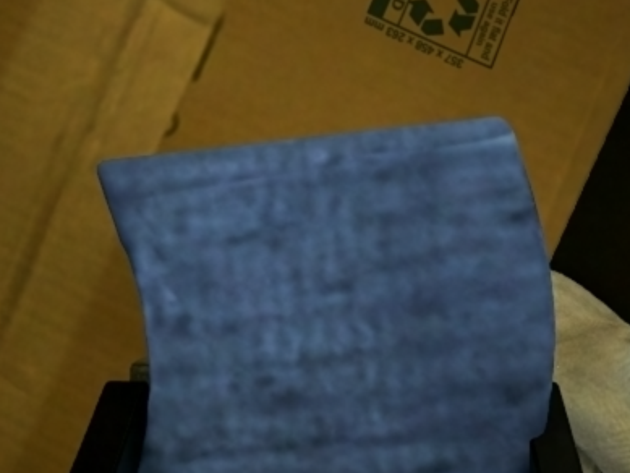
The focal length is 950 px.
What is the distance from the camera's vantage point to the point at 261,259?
143 mm

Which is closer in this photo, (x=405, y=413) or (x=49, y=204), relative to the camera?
(x=405, y=413)

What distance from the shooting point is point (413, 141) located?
0.139 metres

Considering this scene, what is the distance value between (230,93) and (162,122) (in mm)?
28

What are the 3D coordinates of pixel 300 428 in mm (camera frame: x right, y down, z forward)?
(-2, 29, 145)

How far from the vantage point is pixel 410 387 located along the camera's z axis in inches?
5.61

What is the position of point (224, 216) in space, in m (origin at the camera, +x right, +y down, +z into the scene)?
(-0.014, -0.003, 0.143)

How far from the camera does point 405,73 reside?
34.7 cm

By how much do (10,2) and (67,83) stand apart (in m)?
0.037

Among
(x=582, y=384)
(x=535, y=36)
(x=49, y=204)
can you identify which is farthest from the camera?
(x=582, y=384)

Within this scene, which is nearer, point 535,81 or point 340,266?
point 340,266

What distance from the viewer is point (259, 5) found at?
350 mm

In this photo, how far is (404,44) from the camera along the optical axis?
1.135 ft

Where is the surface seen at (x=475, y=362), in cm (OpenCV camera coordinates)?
(2.4, 1.9, 14.1)

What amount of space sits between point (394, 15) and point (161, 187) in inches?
8.70

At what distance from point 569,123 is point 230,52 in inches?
5.00

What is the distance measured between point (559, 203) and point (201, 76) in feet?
0.459

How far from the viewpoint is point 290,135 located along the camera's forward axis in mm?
352

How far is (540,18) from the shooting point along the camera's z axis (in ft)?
1.116

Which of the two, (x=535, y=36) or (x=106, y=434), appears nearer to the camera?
(x=106, y=434)

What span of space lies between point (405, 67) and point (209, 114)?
7.5cm

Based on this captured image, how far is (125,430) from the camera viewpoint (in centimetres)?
14.5

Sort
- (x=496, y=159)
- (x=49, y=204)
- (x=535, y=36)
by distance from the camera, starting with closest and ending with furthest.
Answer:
(x=496, y=159), (x=535, y=36), (x=49, y=204)
